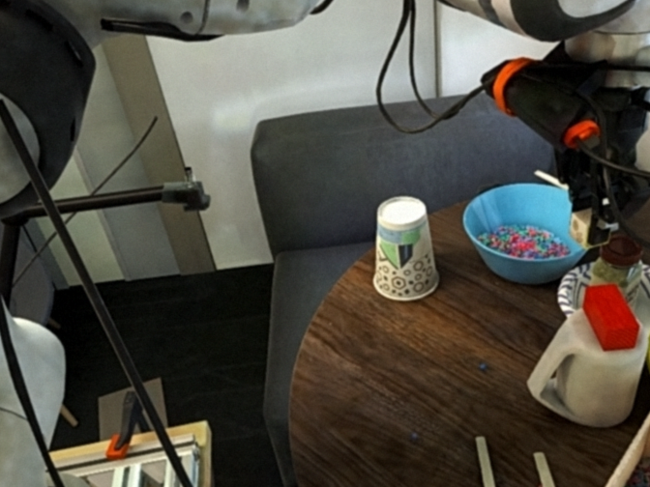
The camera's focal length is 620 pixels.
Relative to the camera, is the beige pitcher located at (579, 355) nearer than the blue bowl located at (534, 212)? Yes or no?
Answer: Yes.
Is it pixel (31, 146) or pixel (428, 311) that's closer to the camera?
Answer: pixel (31, 146)
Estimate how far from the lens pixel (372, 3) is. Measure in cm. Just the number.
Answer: 199.8
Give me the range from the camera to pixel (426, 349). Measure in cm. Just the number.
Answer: 73.6
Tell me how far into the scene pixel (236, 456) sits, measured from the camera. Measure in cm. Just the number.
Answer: 187.8
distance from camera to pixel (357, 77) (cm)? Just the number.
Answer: 214.5
